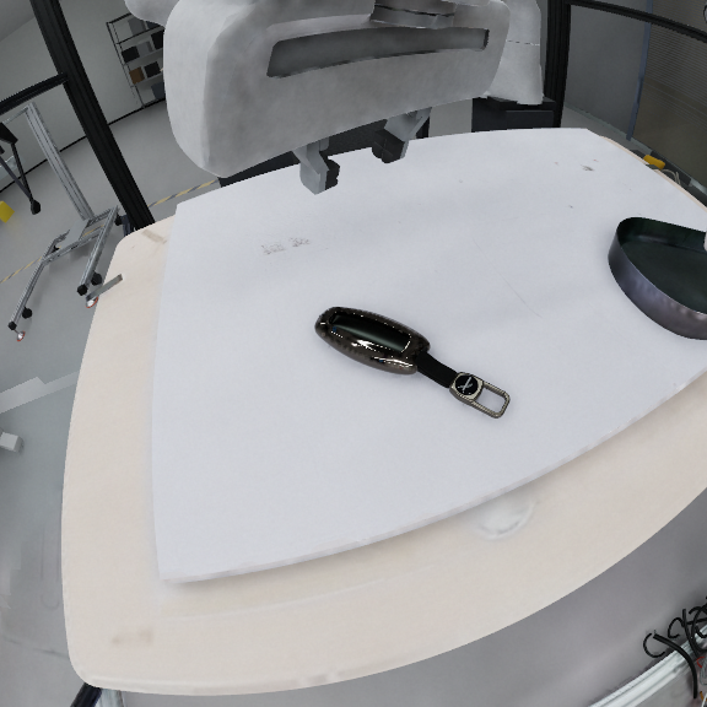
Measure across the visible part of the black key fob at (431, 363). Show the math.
True size ~ 15.1 cm
Opposite edges: (319, 317), (509, 395)
Size in pixels = sqrt((509 - 319)**2 + (395 - 317)**2) = 205 px
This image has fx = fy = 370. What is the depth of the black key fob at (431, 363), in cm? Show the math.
Distance = focal length * true size / size in pixels = 370 * 15.1 / 205 = 27.3 cm
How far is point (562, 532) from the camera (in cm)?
18.8
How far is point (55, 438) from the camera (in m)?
1.038
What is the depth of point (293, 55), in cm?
10.1
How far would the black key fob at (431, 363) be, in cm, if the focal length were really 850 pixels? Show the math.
Distance = focal length * true size / size in pixels = 850 * 15.1 / 205 = 62.6 cm
